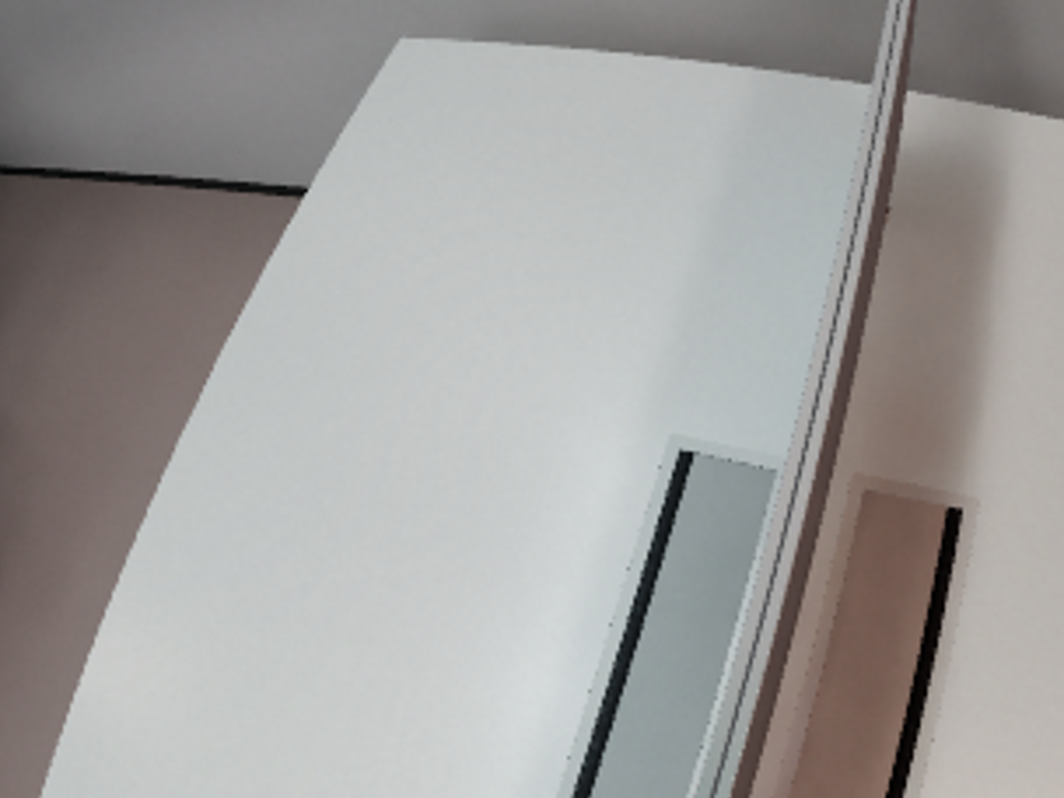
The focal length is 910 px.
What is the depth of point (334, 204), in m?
1.089
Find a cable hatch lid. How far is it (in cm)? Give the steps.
Location: (694, 663)
Edges: (640, 640), (723, 665)
Span in pixels = sqrt((723 - 640)^2 + (665 - 640)^2) = 87 px
True span: about 7.8 cm
Distance = focal length * true span / span in pixels = 910 * 7.8 / 87 = 81.6 cm
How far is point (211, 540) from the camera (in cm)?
89.2
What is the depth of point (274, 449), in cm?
93.5
